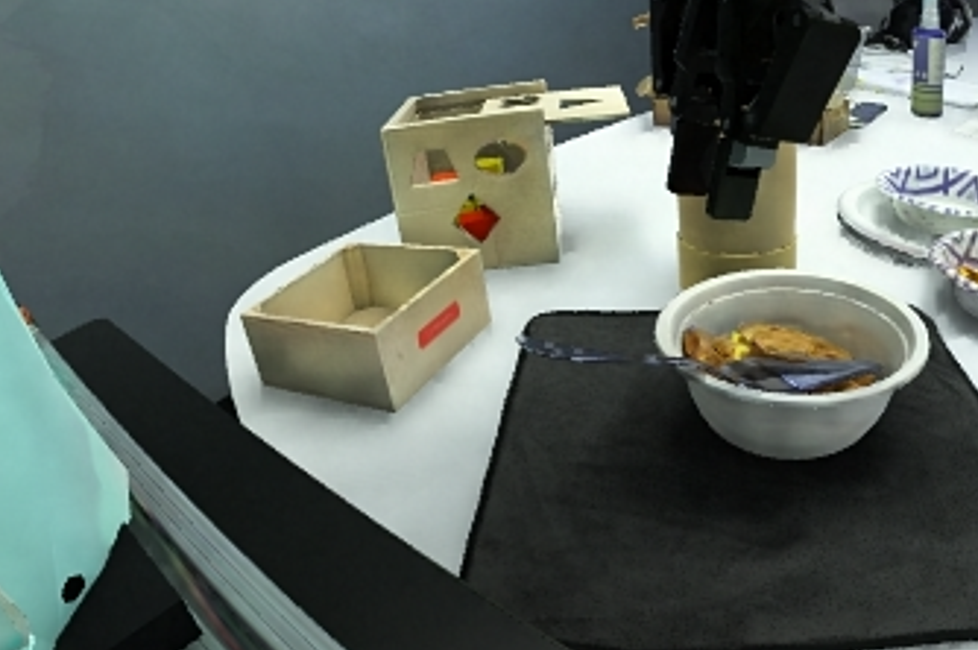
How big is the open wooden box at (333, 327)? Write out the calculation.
Actual span ≈ 17.9 cm
Edge pixels: (243, 327), (483, 327)
Span in the image = 483 − 243 = 240 px
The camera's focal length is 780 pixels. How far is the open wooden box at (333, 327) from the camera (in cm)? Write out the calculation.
Depth = focal length × actual span ÷ span in the image = 780 × 17.9 ÷ 240 = 58.2 cm
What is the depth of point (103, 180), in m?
1.449
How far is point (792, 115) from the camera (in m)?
0.288
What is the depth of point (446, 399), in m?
0.517
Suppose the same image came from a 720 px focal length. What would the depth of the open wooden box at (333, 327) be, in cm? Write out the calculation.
Depth = focal length × actual span ÷ span in the image = 720 × 17.9 ÷ 240 = 53.7 cm
